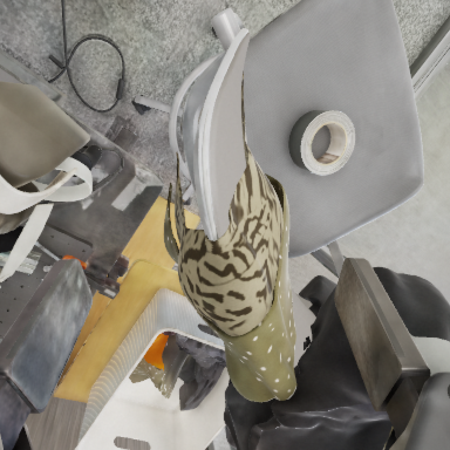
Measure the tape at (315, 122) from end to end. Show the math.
Actual size ~ 13.2 cm
Opposite edges: (288, 142), (355, 142)
Apparent size = 355 - 288 = 67 px
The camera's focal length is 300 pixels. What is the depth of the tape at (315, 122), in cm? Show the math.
Depth = focal length * actual size / apparent size = 300 * 13.2 / 67 = 59.1 cm
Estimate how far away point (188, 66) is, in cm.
120.1
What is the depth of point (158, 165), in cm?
130.3
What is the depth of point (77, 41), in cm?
108.4
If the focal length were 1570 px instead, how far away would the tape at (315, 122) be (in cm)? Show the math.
Depth = focal length * actual size / apparent size = 1570 * 13.2 / 67 = 309.3 cm
